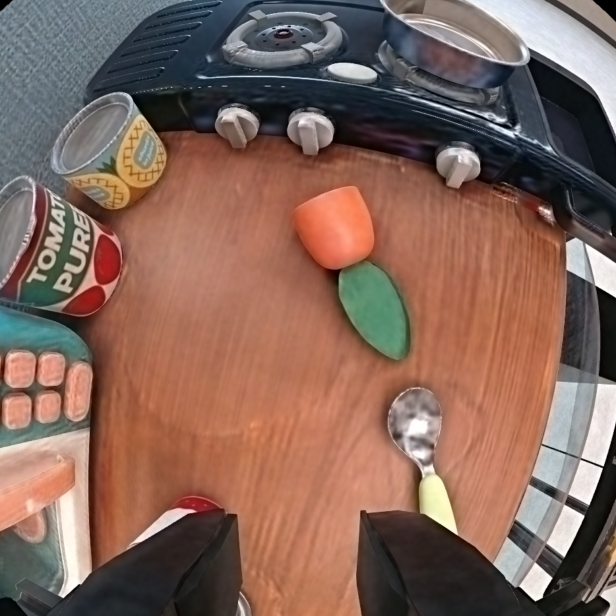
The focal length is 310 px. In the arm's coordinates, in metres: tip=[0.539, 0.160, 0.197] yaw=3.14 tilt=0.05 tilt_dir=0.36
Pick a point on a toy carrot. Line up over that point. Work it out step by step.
Toy carrot: at (339, 232)
Going straight down, the gripper lands at: (308, 448)
Error right in the picture: about 0.015 m
Error up in the picture: about 0.105 m
Picture right, in the arm's axes = (cos(yaw), sin(yaw)) = (cos(3.14), sin(3.14)) = (-1.000, 0.002)
Picture up, in the arm's axes = (-sin(yaw), cos(yaw)) = (-0.002, -1.000)
Move = error right * picture right + error up * picture up = 0.015 * (-1.000, 0.002) + 0.105 * (-0.002, -1.000) = (-0.015, -0.105) m
New position = tip + move = (0.539, 0.160) + (-0.015, -0.105) = (0.524, 0.055) m
Length of the move = sqrt((-0.015)^2 + (-0.105)^2) = 0.106 m
Lined up already (within 0.02 m)? 0.106 >= 0.02, so no
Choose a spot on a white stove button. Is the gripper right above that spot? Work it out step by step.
White stove button: at (340, 74)
Going straight down, the gripper lands at: (308, 448)
Error right in the picture: about 0.021 m
Error up in the picture: about 0.210 m
Picture right, in the arm's axes = (cos(yaw), sin(yaw)) = (cos(3.14), sin(3.14)) = (-1.000, 0.002)
Picture up, in the arm's axes = (-sin(yaw), cos(yaw)) = (-0.002, -1.000)
Move = error right * picture right + error up * picture up = 0.021 * (-1.000, 0.002) + 0.210 * (-0.002, -1.000) = (-0.021, -0.210) m
New position = tip + move = (0.539, 0.160) + (-0.021, -0.210) = (0.518, -0.050) m
Length of the move = sqrt((-0.021)^2 + (-0.210)^2) = 0.211 m
Lined up (within 0.02 m)? 0.211 >= 0.02, so no
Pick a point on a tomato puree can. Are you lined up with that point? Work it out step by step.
Tomato puree can: at (37, 270)
Going straight down, the gripper lands at: (308, 448)
Error right in the picture: about -0.129 m
Error up in the picture: about 0.089 m
Picture right, in the arm's axes = (cos(yaw), sin(yaw)) = (cos(3.14), sin(3.14)) = (-1.000, 0.002)
Picture up, in the arm's axes = (-sin(yaw), cos(yaw)) = (-0.002, -1.000)
Move = error right * picture right + error up * picture up = -0.129 * (-1.000, 0.002) + 0.089 * (-0.002, -1.000) = (0.129, -0.089) m
New position = tip + move = (0.539, 0.160) + (0.129, -0.089) = (0.668, 0.071) m
Length of the move = sqrt(0.129^2 + (-0.089)^2) = 0.157 m
Lined up (within 0.02 m)? 0.157 >= 0.02, so no
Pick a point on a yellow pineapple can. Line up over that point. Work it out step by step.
Yellow pineapple can: at (111, 143)
Going straight down, the gripper lands at: (308, 448)
Error right in the picture: about -0.107 m
Error up in the picture: about 0.165 m
Picture right, in the arm's axes = (cos(yaw), sin(yaw)) = (cos(3.14), sin(3.14)) = (-1.000, 0.002)
Picture up, in the arm's axes = (-sin(yaw), cos(yaw)) = (-0.002, -1.000)
Move = error right * picture right + error up * picture up = -0.107 * (-1.000, 0.002) + 0.165 * (-0.002, -1.000) = (0.107, -0.165) m
New position = tip + move = (0.539, 0.160) + (0.107, -0.165) = (0.646, -0.005) m
Length of the move = sqrt(0.107^2 + (-0.165)^2) = 0.197 m
Lined up already (within 0.02 m)? 0.197 >= 0.02, so no
